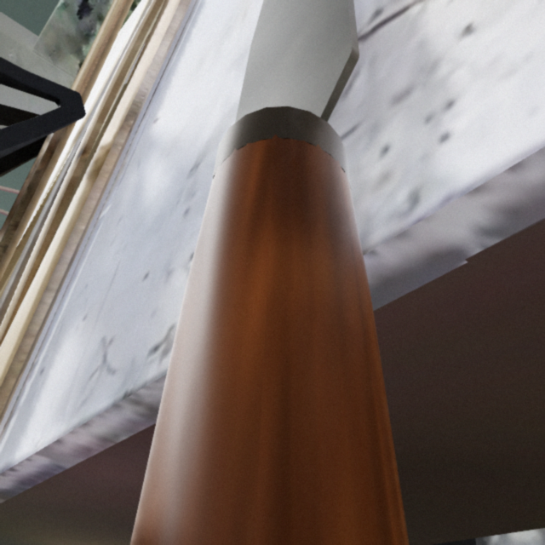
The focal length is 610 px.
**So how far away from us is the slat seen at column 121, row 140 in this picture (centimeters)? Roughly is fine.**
36 centimeters

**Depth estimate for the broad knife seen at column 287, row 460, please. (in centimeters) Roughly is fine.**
7 centimeters

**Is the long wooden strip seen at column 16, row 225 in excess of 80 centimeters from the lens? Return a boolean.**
false

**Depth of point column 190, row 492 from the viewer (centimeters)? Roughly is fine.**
7 centimeters

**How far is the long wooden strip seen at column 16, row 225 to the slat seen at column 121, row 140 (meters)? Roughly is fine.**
0.08 meters

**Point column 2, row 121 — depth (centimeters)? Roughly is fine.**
37 centimeters

